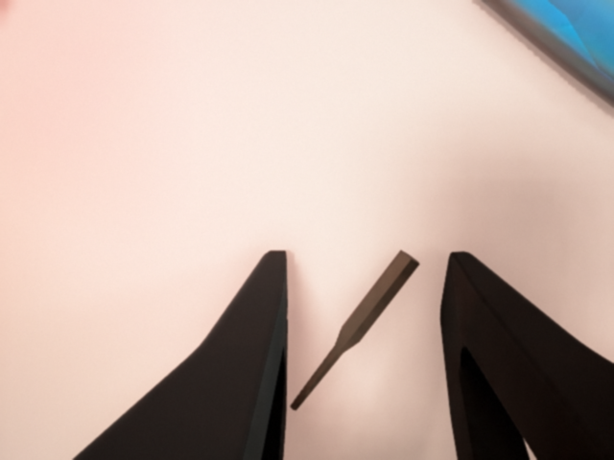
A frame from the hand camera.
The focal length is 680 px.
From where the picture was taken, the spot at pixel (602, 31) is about 9cm away.
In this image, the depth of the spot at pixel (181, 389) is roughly 6cm.
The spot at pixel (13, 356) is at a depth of 11cm.
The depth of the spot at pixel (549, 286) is 11cm.
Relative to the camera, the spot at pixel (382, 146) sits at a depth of 11cm.
